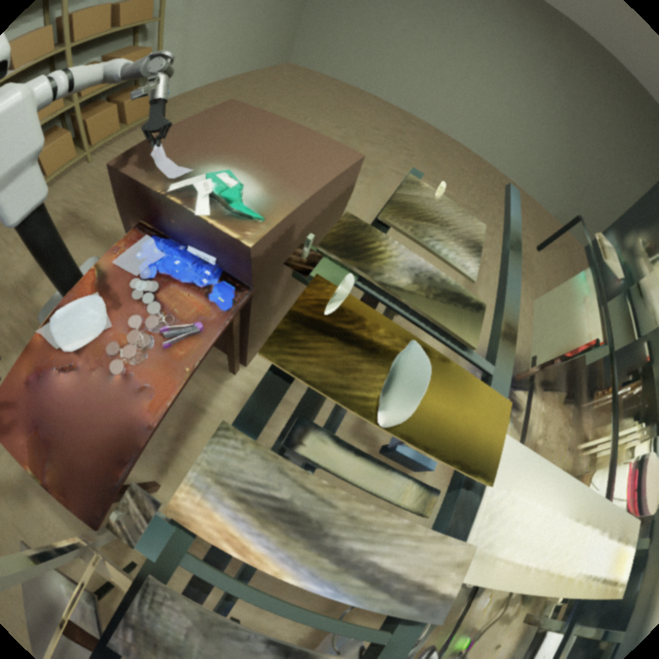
* **z offset the thin whitish sheet seen at [166, 164] from the point at [150, 117]:** 0.110 metres
* **measured depth of the green cloth seen at [227, 192]:** 0.719 metres
* **camera-nearest of the point at [370, 287] and the point at [383, 640]:** the point at [383, 640]
* **the point at [329, 631] or the point at [186, 259] in front:** the point at [329, 631]
* **depth at the white plastic bag seen at [74, 319]:** 0.649 metres
* **distance the white plastic bag seen at [74, 319] to the green cloth seen at [227, 192]:** 0.568 metres
